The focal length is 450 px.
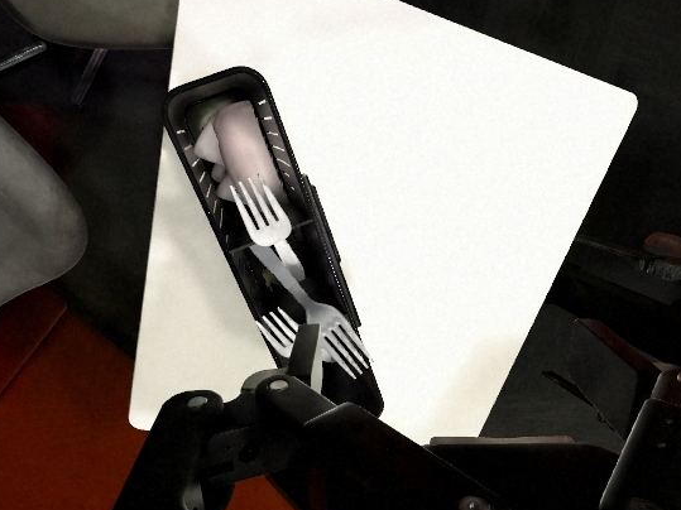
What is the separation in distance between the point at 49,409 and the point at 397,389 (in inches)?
19.02

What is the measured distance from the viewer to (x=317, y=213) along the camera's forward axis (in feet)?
1.015

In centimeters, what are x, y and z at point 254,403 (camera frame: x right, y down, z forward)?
(-2.2, 3.8, 11.2)

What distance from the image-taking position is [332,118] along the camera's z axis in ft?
1.270

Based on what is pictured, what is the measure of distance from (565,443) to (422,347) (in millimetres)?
389

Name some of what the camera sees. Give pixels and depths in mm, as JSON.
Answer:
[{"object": "white fork", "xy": [276, 235], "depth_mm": 282}]

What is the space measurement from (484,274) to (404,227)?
107 mm

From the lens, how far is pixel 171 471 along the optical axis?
8.2cm

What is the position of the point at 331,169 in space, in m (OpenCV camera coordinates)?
(-0.007, -0.073, 0.398)

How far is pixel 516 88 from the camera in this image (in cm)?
42.4

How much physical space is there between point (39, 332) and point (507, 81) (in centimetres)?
74.3

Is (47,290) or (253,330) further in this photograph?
(47,290)

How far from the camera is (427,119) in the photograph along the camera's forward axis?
40.9cm

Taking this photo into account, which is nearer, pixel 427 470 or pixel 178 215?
pixel 427 470

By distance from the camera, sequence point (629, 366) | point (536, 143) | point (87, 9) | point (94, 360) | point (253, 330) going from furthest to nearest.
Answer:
point (94, 360) → point (87, 9) → point (536, 143) → point (253, 330) → point (629, 366)

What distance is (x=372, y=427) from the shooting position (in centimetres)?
8.6

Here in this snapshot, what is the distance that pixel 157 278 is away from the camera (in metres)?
0.382

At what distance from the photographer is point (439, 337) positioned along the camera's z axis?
1.557 feet
